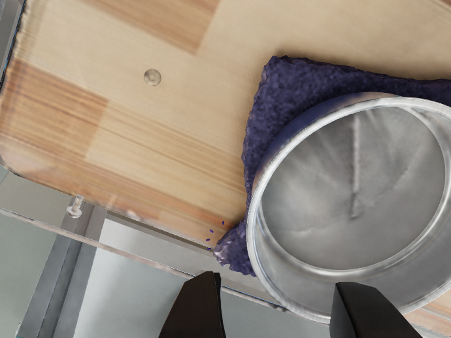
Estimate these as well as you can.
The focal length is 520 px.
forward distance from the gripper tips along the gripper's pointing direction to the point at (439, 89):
2.8 inches
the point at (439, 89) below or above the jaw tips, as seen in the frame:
above
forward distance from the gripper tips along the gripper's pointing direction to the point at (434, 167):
2.7 inches
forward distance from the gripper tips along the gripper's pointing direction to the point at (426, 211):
2.7 inches
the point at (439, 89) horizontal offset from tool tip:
right: 2.7 inches
